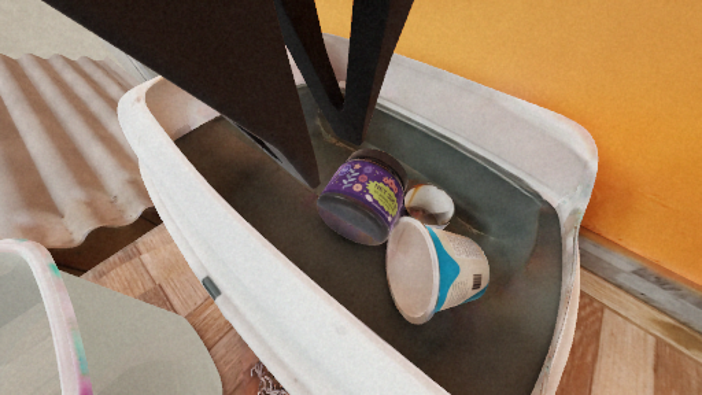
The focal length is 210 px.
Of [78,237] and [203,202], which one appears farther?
[78,237]

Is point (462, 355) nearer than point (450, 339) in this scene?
Yes

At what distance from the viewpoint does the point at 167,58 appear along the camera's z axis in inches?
0.82

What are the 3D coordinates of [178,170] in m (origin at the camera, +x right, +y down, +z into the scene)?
(-0.104, -0.016, 0.127)

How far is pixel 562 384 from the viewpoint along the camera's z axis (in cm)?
21.8

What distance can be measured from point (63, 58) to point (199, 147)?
1196 millimetres

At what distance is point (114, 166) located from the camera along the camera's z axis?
0.477m

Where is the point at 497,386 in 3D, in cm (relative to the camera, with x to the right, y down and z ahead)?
(10.9, 14.0, 15.7)

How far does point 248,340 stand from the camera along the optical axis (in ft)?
0.467

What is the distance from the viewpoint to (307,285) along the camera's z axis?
3.55 inches

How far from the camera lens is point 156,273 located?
0.916 feet

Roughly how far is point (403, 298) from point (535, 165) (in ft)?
0.654

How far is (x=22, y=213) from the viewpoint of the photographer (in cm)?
35.9

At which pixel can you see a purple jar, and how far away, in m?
[361,199], 0.217 m

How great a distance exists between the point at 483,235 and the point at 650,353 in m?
0.199

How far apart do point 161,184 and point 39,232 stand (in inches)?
17.41

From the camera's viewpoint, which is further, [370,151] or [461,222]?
[461,222]

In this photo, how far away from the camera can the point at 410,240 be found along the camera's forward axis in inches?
10.41
